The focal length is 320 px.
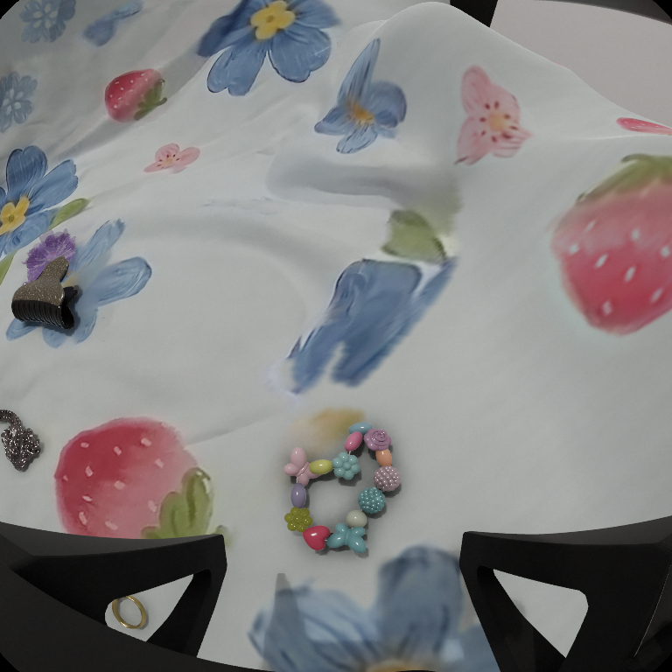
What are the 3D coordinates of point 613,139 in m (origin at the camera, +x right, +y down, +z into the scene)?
(0.238, -0.168, 0.160)

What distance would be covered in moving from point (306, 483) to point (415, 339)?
0.381 feet

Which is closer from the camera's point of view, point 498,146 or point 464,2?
point 498,146

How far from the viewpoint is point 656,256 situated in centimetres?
12.1

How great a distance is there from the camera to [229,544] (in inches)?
5.09

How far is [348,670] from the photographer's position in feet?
0.300

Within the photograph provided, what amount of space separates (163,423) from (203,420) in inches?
1.11

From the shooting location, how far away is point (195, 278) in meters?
0.252

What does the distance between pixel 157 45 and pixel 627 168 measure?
2.115ft

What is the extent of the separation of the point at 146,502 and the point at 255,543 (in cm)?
6.7

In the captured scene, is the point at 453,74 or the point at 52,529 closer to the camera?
the point at 52,529

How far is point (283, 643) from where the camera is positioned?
102 mm

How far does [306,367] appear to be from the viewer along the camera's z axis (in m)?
0.196

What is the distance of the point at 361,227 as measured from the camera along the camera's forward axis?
0.917 ft

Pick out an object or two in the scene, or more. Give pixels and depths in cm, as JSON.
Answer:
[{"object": "chain necklace", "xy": [22, 459], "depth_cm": 13.3}, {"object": "colorful bead bracelet", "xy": [390, 481], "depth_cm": 13.9}]

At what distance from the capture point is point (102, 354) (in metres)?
0.198

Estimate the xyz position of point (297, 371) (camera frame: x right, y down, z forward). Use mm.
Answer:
(-24, 22, 194)

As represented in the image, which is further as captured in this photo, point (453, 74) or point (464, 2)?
point (464, 2)
